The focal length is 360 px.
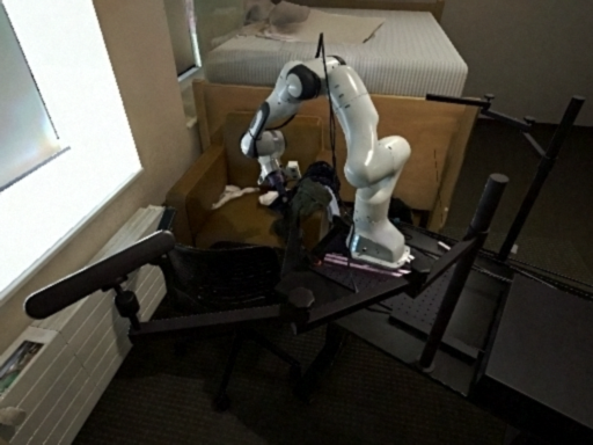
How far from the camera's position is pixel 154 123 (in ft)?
6.23

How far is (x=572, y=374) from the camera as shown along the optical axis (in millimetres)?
897

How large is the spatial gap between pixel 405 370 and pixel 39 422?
4.988 ft

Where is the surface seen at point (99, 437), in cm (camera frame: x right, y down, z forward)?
(-83.8, 91.2, 153.7)

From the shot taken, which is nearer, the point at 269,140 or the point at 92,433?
the point at 269,140

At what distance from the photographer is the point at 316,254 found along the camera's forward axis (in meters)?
1.37

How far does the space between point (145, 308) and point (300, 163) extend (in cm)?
114.8

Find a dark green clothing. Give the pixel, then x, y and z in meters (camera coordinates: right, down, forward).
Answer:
(305, 196), at (0.041, -0.122, 1.696)

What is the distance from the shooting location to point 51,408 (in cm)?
125.8

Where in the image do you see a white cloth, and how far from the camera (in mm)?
(233, 194), 2199 mm

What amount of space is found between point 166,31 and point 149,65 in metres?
0.25

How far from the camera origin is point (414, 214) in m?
2.53

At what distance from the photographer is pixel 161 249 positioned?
45.4 cm

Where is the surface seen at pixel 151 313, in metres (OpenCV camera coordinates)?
(-0.738, 0.461, 1.837)

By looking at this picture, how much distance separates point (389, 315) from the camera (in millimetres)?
1111

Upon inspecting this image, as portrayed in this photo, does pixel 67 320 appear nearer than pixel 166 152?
Yes

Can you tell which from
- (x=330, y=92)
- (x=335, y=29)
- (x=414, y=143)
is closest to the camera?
(x=330, y=92)

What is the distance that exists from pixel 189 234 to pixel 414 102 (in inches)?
57.00

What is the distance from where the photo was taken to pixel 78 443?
151.8 cm
